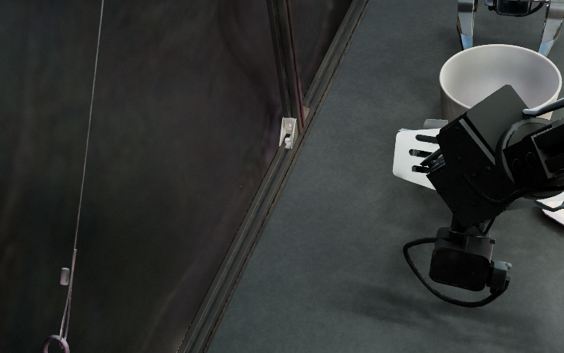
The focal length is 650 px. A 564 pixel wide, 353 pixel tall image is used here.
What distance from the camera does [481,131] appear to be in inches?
14.56

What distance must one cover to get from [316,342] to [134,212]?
0.22 metres

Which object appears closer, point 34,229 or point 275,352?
point 34,229

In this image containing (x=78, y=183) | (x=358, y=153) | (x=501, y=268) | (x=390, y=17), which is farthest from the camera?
(x=390, y=17)

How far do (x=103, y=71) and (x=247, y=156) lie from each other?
291 millimetres

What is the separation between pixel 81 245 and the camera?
18.46 inches

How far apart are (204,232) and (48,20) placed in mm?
309

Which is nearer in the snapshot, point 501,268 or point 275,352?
point 501,268

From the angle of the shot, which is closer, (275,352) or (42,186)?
(42,186)

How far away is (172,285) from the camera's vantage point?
2.092 ft

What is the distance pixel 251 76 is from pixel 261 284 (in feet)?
0.81

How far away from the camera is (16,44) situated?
38.4 cm

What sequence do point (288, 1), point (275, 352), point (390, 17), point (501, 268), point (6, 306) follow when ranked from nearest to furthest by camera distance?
1. point (6, 306)
2. point (501, 268)
3. point (275, 352)
4. point (288, 1)
5. point (390, 17)

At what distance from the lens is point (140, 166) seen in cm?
52.3

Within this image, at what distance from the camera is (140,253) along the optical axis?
1.806 feet

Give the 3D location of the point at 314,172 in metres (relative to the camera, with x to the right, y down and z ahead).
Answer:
(0.039, -0.005, 0.784)

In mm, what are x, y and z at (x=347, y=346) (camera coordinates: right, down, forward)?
(62, 161, 614)

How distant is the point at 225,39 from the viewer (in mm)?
735

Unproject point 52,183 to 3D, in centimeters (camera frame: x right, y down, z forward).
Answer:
(-15.1, 0.5, 42.7)

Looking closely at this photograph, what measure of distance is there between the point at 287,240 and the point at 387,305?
135mm

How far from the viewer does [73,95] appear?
0.44 m

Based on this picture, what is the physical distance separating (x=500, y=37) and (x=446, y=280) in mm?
487

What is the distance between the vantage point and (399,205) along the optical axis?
731 millimetres
